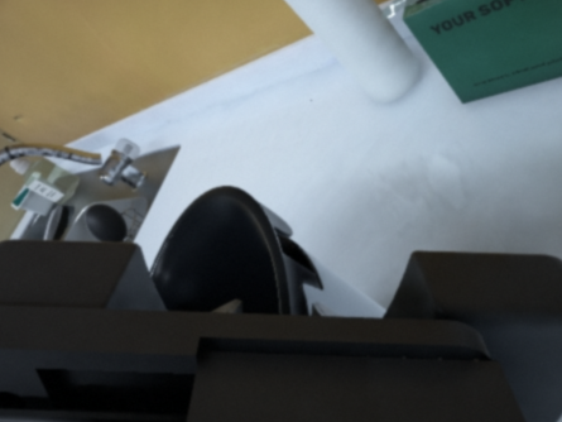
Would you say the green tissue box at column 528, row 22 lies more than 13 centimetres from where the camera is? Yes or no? Yes
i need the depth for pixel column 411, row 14 About 33.4 centimetres.
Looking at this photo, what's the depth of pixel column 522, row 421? Its depth is about 3.9 centimetres.
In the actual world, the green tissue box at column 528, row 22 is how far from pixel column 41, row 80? Estimated: 102.3 centimetres.
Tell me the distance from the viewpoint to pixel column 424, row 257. Approximately 5.4 centimetres.
